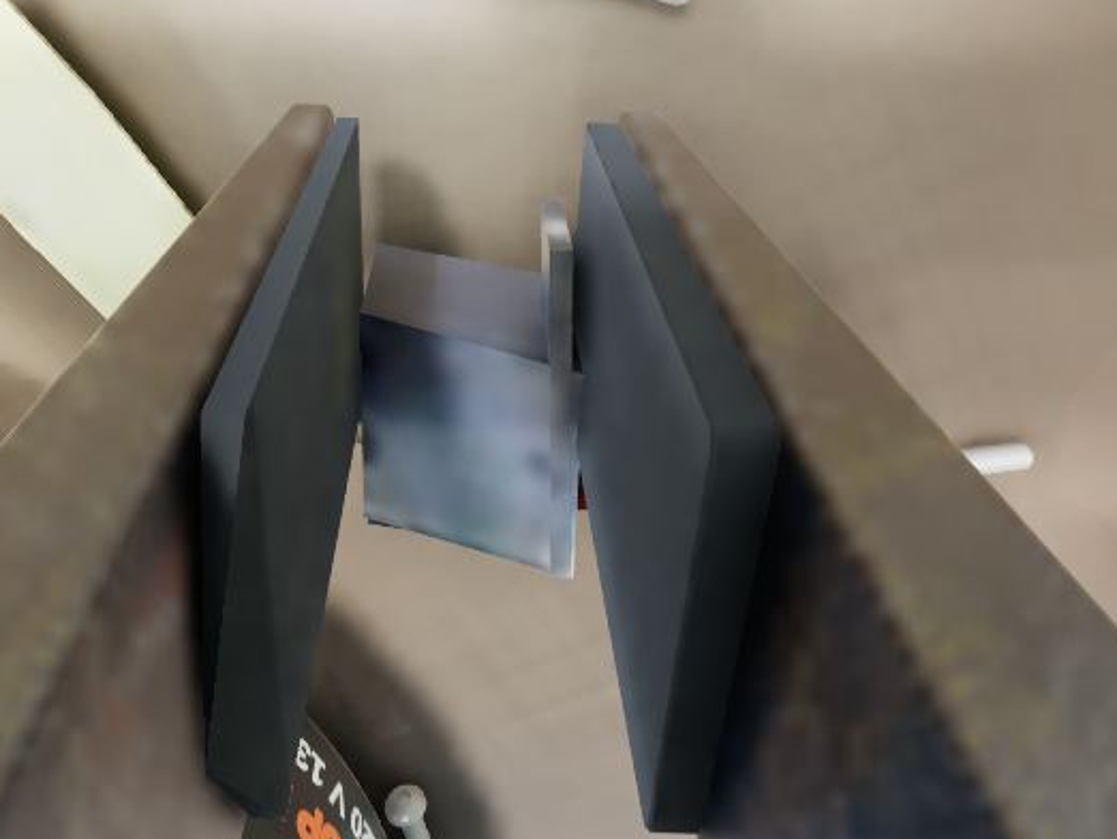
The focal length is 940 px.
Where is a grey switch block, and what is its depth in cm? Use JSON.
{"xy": [450, 450], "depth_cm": 9.3}
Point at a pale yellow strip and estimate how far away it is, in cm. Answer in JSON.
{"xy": [24, 125], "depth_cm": 10.5}
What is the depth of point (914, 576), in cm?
3.2
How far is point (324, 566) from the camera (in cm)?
6.9
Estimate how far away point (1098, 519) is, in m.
0.133
